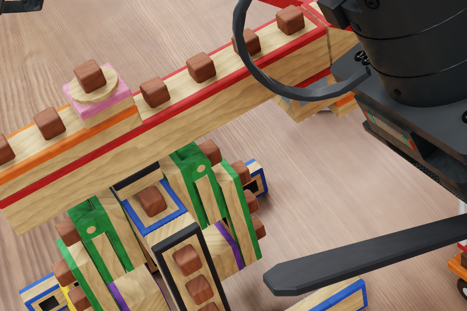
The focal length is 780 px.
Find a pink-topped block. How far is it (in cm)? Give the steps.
Location: (98, 103)
Opposite edges: (82, 63), (110, 117)
Size in pixels = sqrt((110 - 82)**2 + (117 - 63)**2) = 61 px
True size ~ 3.3 cm
Distance from the camera = focal length * true size / size in pixels = 780 * 3.3 / 61 = 42.2 cm
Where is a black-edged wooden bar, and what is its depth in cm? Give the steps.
Location: (179, 239)
Opposite edges: (172, 298), (218, 276)
Size in pixels = sqrt((218 - 172)**2 + (298 - 276)**2) = 51 px
True size ~ 3.3 cm
Distance from the camera = focal length * true size / size in pixels = 780 * 3.3 / 51 = 50.5 cm
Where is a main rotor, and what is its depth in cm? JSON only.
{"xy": [370, 260], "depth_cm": 32.2}
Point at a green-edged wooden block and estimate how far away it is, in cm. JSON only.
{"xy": [98, 297], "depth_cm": 53.2}
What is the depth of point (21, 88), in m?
0.855
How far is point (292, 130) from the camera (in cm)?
72.0
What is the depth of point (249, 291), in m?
0.617
